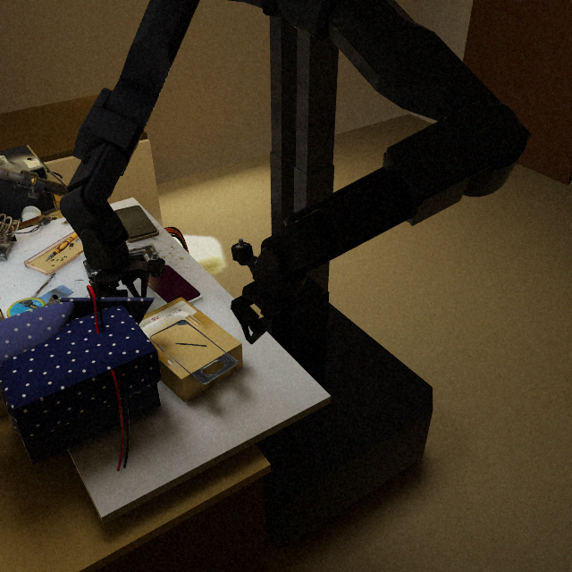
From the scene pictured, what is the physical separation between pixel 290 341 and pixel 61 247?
25.59 inches

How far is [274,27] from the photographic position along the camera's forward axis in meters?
1.193

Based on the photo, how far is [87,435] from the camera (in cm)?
97.2

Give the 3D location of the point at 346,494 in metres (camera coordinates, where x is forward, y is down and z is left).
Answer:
(1.613, 0.558, -0.161)

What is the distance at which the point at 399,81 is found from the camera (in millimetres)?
836

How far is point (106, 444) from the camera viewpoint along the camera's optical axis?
3.207 ft

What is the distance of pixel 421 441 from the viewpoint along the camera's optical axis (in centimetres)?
172.4

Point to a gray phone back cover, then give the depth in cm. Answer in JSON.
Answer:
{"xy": [201, 379], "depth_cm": 101.6}

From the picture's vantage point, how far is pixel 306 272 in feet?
2.885

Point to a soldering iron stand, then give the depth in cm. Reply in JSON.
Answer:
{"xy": [6, 244], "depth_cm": 141.8}

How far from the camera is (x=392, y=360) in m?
1.820

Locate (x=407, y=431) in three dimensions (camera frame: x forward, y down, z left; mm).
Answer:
(1637, 394, -328)

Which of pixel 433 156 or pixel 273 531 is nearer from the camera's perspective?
pixel 433 156

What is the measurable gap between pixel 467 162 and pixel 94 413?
67.0 cm

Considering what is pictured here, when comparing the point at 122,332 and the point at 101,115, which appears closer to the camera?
the point at 122,332

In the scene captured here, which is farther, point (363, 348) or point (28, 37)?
point (28, 37)

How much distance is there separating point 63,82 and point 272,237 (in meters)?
2.300

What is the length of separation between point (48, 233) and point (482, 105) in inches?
43.89

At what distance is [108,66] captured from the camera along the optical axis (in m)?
2.803
